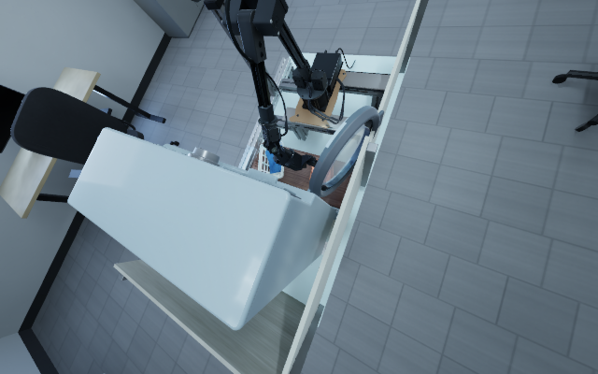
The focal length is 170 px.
> What depth does the camera see the white basket located at (x=277, y=174) at in millimeters? Number only.
723
> dist point (x=459, y=309) to the washing machine door located at (x=349, y=145) in millimeters? Number only.
1446
> Quick one: depth of the washing machine door located at (x=349, y=145) in millimeters? Number only.
425
> Which of point (x=513, y=160) and point (x=408, y=97) is the camera farther from?
point (x=408, y=97)
> What depth does the camera see point (x=533, y=134) at in millimeters? Number only.
1188
> What is the depth value of point (x=497, y=242) in millimeters? Number only.
1131
> How far does point (x=459, y=309) lie from the point of view of this shot in millimeters? Number only.
1122
> What's the distance to point (x=538, y=157) from the camera position in millimeters? Number only.
1155
